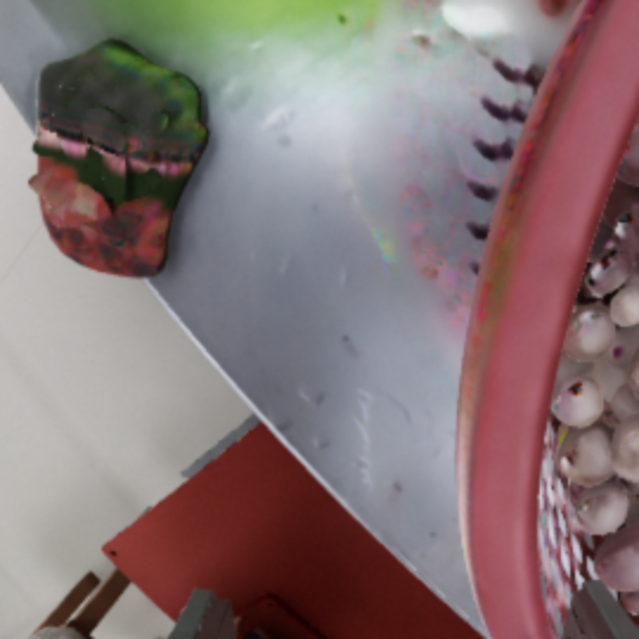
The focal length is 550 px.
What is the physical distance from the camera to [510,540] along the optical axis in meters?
0.109

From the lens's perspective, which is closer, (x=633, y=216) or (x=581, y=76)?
(x=581, y=76)

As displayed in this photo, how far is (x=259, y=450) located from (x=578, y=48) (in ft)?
2.084

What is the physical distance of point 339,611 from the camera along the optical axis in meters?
0.708

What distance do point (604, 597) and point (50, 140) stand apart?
0.909 feet

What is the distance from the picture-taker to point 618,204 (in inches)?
6.40

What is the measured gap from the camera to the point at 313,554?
691mm

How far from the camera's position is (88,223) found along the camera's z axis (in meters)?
0.248

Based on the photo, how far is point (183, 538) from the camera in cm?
73.3

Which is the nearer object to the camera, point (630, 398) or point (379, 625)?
point (630, 398)

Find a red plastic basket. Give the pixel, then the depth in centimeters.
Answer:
(604, 55), 7.8 centimeters

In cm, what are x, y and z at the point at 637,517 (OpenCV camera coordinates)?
(12.7, 8.4, 19.0)

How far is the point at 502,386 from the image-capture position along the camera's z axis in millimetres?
99

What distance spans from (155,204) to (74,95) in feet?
0.225

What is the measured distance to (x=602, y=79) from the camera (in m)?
0.079

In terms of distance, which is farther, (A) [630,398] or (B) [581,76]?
(A) [630,398]

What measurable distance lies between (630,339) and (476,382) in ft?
0.309

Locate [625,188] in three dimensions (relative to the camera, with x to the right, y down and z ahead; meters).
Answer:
(0.102, -0.043, 0.160)
